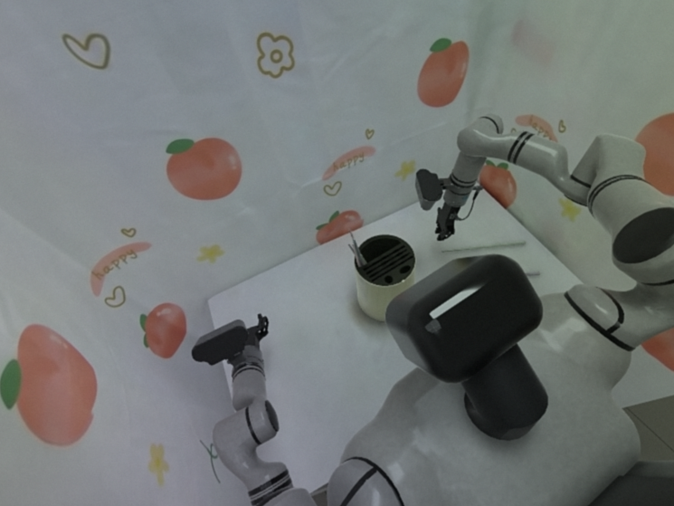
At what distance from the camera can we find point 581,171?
52.3 cm

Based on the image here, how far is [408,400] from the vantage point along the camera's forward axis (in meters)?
0.342

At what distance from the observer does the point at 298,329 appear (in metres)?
0.914

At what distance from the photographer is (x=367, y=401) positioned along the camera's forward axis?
0.791 meters

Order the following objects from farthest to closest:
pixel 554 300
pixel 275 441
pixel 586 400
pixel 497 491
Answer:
pixel 275 441 > pixel 554 300 > pixel 586 400 > pixel 497 491

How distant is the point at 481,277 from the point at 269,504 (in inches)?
9.32

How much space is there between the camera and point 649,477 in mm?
261

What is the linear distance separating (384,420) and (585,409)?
0.634 ft

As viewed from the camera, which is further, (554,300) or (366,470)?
(554,300)

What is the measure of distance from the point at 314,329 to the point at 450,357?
0.690 meters

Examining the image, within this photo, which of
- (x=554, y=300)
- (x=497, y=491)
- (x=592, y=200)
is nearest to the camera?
(x=497, y=491)

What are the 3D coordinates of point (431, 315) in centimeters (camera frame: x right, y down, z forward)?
(7.3, 4.8, 25.1)

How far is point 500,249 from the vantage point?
3.172ft

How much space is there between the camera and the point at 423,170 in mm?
756

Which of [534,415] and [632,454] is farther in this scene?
[632,454]

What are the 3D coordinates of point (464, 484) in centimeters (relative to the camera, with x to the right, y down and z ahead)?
(11.6, 21.1, 29.6)

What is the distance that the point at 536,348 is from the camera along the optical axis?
1.146ft

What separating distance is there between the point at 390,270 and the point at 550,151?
1.256 ft

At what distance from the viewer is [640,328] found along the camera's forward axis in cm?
32.9

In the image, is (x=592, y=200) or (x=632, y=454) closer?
(x=632, y=454)

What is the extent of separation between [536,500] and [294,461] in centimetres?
59.5

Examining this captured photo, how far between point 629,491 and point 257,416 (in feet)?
1.339

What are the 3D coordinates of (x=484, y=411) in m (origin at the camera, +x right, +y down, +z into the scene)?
(0.129, 0.139, 0.286)
